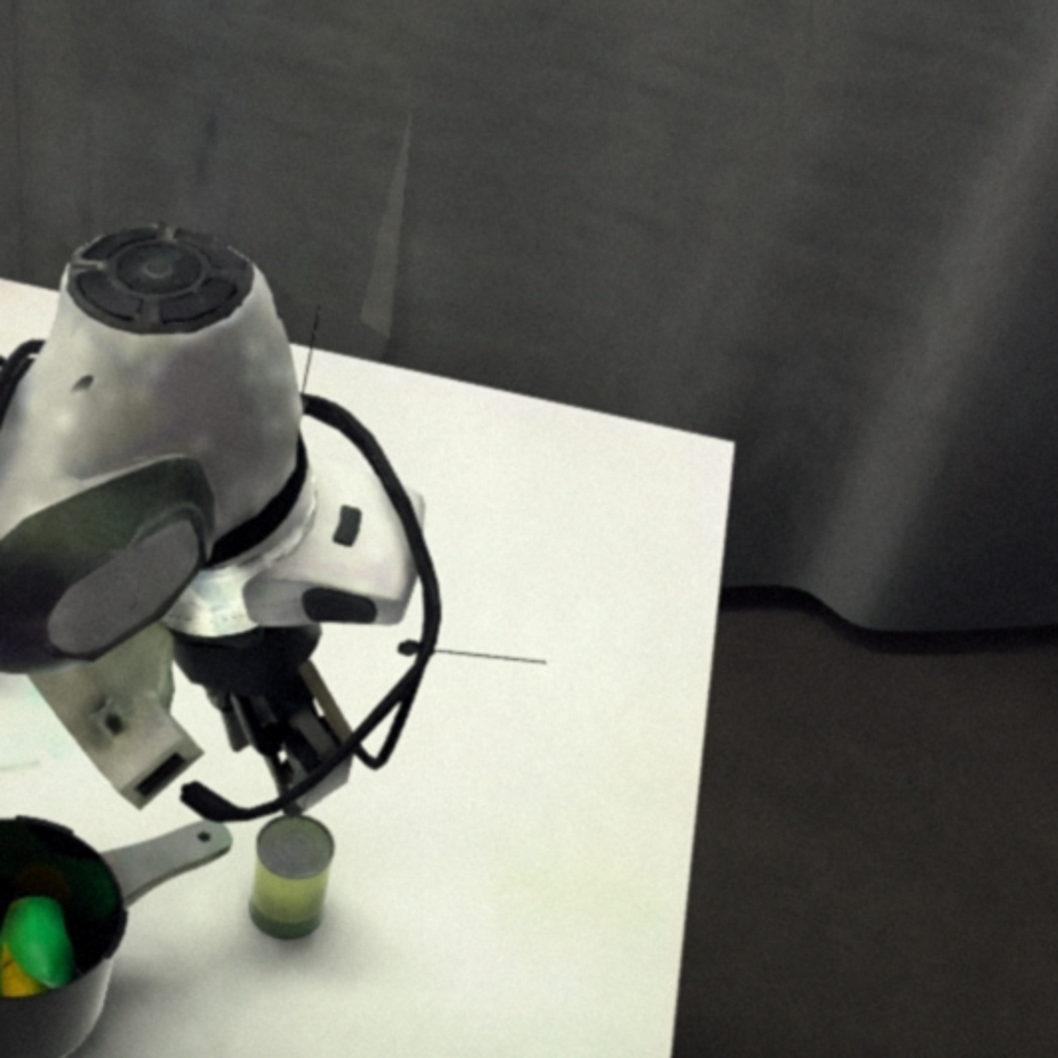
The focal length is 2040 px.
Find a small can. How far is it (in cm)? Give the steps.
Pixel: (283, 881)
Edges: (253, 872), (328, 881)
Span in pixels = sqrt((328 - 253)^2 + (881 - 872)^2) = 76 px
Physical span: about 4.1 cm
Depth = focal length * physical span / span in pixels = 2040 * 4.1 / 76 = 110.1 cm
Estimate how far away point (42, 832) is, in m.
1.072
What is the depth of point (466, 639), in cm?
132.5
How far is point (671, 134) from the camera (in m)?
1.985
